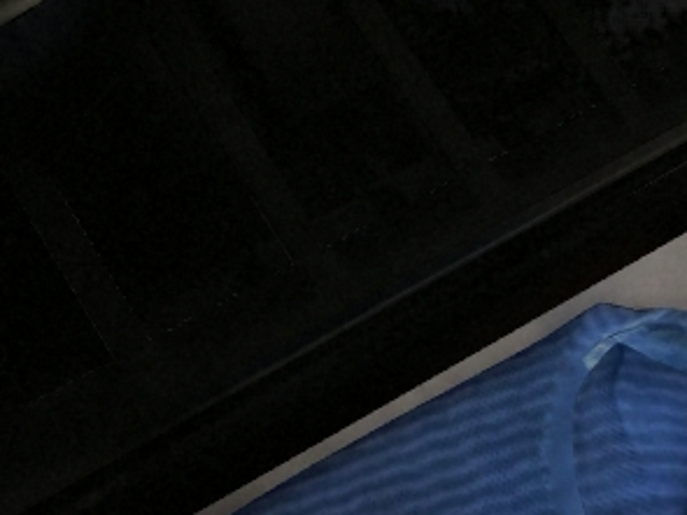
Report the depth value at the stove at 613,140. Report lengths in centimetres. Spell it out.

Thirty-three centimetres.

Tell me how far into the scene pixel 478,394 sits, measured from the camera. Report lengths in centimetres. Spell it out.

Thirty-three centimetres.

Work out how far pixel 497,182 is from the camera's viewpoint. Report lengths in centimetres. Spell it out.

Thirty-two centimetres.

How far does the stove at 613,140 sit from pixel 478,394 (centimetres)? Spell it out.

Eight centimetres.

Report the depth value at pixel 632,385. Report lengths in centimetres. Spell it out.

Thirty-four centimetres.

